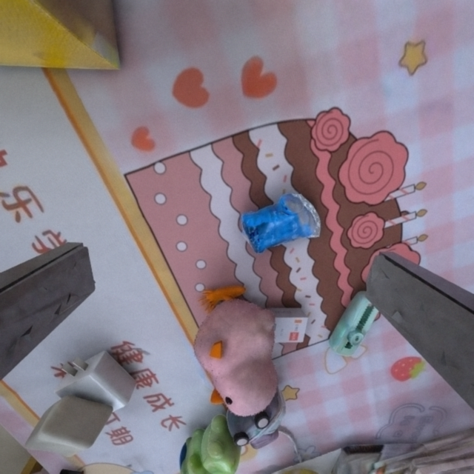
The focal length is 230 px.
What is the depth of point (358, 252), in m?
0.205
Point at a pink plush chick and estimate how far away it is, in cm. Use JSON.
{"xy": [251, 369], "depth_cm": 15.9}
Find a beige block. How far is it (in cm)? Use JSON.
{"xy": [83, 425], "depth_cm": 18.6}
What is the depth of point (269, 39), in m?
0.148
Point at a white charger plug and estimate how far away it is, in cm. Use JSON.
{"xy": [104, 372], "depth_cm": 20.3}
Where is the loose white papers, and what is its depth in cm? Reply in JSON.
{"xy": [320, 466], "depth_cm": 29.9}
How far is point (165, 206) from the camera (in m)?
0.178
